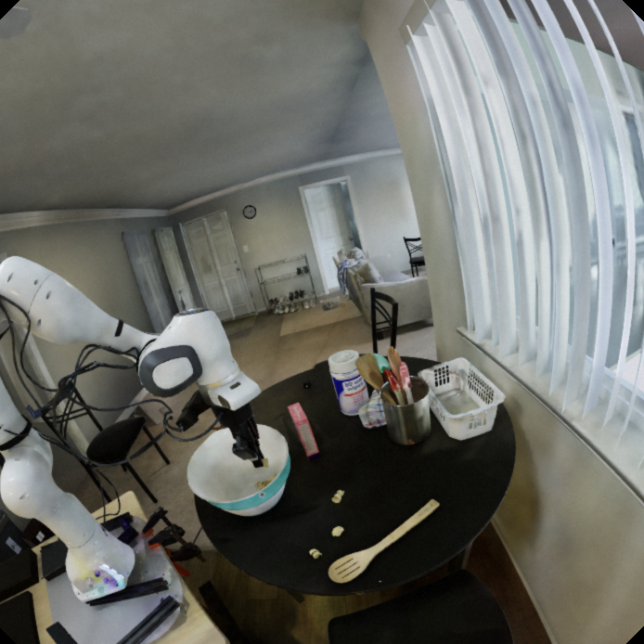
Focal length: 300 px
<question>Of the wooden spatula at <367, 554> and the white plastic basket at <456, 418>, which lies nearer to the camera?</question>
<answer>The wooden spatula.</answer>
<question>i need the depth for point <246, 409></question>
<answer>55.2cm.</answer>
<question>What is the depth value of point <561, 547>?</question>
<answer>53.3cm.</answer>
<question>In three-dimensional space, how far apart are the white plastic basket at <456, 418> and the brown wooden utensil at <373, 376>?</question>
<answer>27.1cm.</answer>
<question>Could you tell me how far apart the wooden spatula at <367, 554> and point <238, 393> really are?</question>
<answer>44.5cm.</answer>
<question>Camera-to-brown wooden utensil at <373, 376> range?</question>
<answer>87.4cm.</answer>
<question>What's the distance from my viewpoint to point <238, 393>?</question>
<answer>49.3cm.</answer>
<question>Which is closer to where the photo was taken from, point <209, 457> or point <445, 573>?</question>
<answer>Point <209, 457>.</answer>
